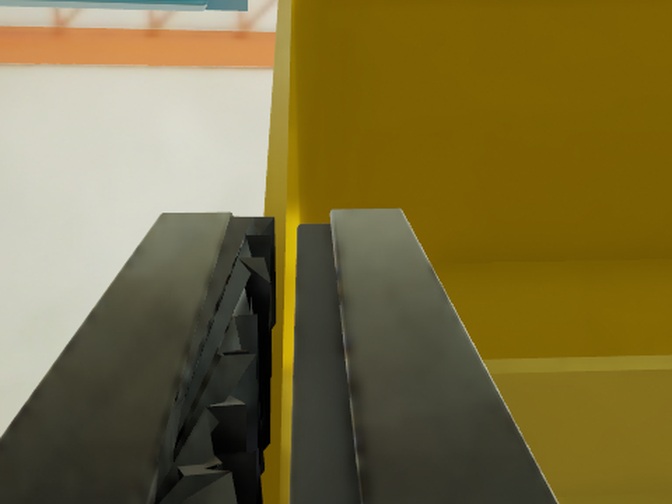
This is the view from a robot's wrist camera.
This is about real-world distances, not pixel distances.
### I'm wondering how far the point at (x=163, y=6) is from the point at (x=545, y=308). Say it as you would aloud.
Forty-one centimetres

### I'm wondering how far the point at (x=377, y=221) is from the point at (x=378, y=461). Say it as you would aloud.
Four centimetres

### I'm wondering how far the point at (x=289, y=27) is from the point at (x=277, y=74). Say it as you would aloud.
Two centimetres

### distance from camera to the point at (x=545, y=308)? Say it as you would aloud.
Twenty-two centimetres

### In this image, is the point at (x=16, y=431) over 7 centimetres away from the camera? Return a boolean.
False

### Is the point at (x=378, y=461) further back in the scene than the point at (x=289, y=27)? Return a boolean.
False

